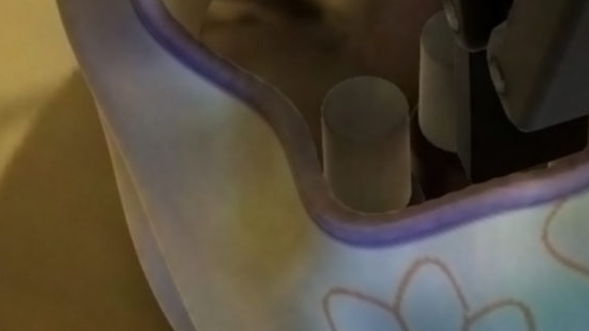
Measured from the camera, the spot at x=20, y=277 is 14.3 inches away.
The spot at x=503, y=182 lies at roughly 9.5 inches from the camera.
The straight-line distance between the spot at x=20, y=277 and the spot at x=23, y=0 is 3.2 inches.
In the real scene, the spot at x=523, y=26 and the spot at x=344, y=196 are separated by 3.3 inches, point to point.
